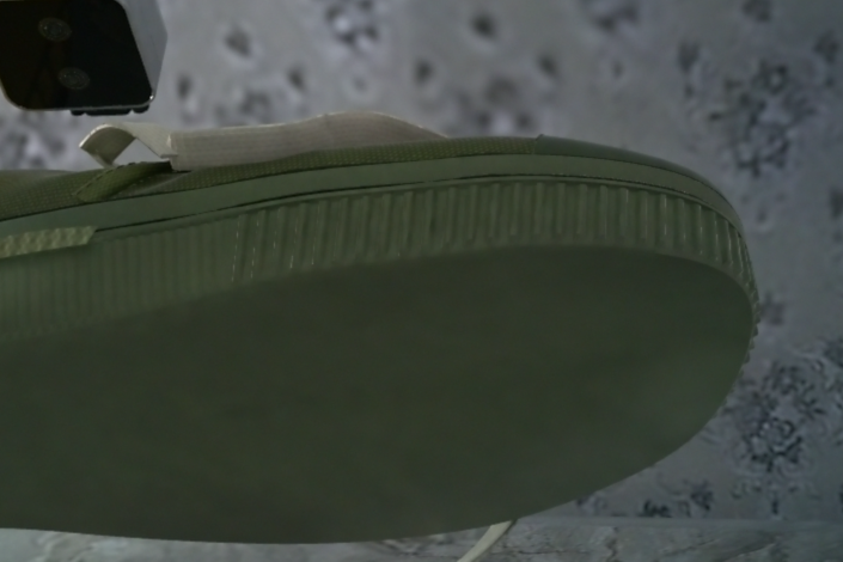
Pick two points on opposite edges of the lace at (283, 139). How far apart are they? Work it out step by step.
True span ≈ 8.1 cm
Edges: (81, 149), (441, 132)
Span in the image = sqrt((441 - 81)^2 + (149 - 132)^2) = 360 px
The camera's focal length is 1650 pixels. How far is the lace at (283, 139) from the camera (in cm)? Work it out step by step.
Distance from the camera = focal length * true span / span in the image = 1650 * 8.1 / 360 = 37.1 cm
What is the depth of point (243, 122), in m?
0.768
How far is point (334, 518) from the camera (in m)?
0.380
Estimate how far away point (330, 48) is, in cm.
74.8
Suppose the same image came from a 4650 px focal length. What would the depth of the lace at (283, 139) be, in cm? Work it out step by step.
Distance from the camera = focal length * true span / span in the image = 4650 * 8.1 / 360 = 104.6 cm
